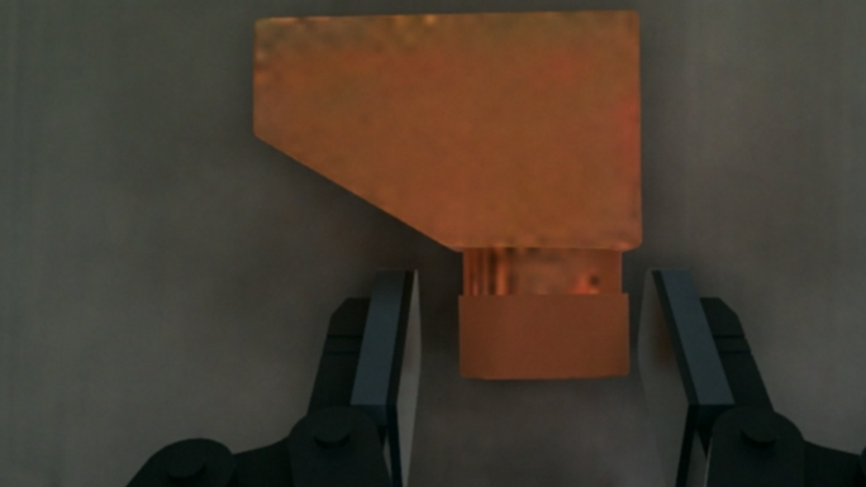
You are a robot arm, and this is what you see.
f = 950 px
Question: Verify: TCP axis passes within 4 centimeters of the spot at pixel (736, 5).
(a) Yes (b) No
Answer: (b) No

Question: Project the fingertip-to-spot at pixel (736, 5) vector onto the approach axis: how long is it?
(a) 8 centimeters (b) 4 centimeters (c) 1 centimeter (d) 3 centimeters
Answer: (b) 4 centimeters

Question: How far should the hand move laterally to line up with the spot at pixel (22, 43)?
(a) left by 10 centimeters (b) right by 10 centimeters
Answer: (a) left by 10 centimeters

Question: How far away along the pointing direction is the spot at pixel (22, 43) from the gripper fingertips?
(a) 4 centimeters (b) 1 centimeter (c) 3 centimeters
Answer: (a) 4 centimeters

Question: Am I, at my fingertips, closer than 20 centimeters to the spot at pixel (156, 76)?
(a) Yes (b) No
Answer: (a) Yes

